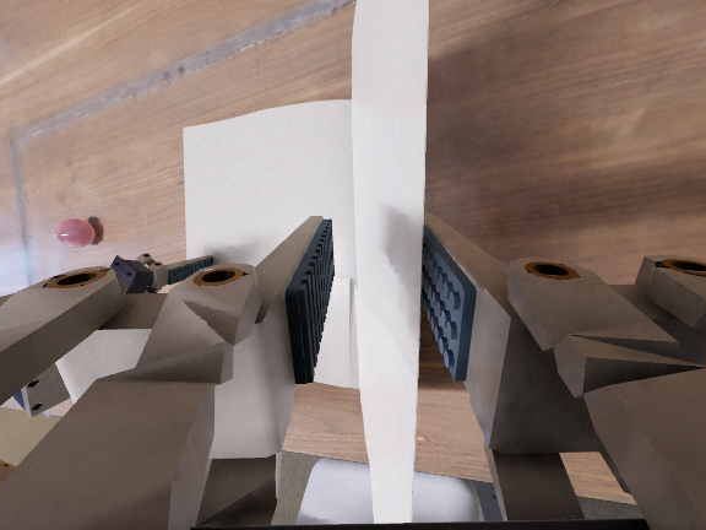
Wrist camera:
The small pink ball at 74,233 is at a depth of 0.44 m.
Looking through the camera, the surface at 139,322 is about 0.04 m away.
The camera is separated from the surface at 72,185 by 0.48 m.
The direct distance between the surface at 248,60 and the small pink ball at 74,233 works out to 0.33 m.
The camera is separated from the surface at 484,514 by 0.85 m.
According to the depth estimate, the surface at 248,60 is 0.35 m from the camera.
